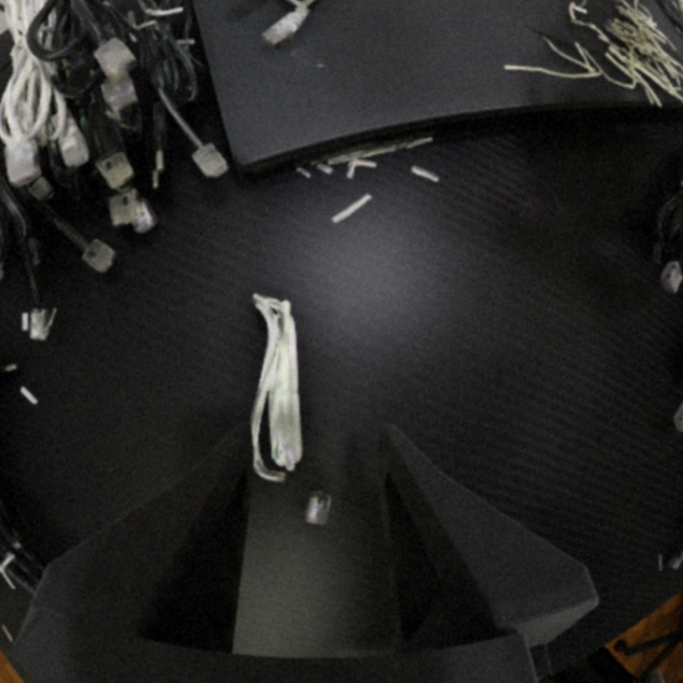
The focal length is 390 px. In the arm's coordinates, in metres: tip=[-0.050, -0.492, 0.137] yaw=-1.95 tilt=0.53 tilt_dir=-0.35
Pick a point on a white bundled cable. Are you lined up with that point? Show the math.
White bundled cable: pixel (279, 376)
Spot straight below the gripper: (317, 411)
Error right in the image ~ -0.014 m
Error up in the image ~ 0.016 m
Image right, in the arm's axes = (cos(yaw), sin(yaw)) = (cos(-1.95), sin(-1.95)) = (-0.370, -0.929)
Image up, in the arm's axes = (-sin(yaw), cos(yaw)) = (0.929, -0.370)
Move = error right * image right + error up * image up = -0.014 * (-0.370, -0.929) + 0.016 * (0.929, -0.370) = (0.020, 0.007) m
Goal = tip + move = (-0.050, -0.492) + (0.020, 0.007) = (-0.030, -0.485) m
Distance to move = sqrt(0.020**2 + 0.007**2) = 0.021 m
Lined up (within 0.02 m)? 0.021 >= 0.02, so no
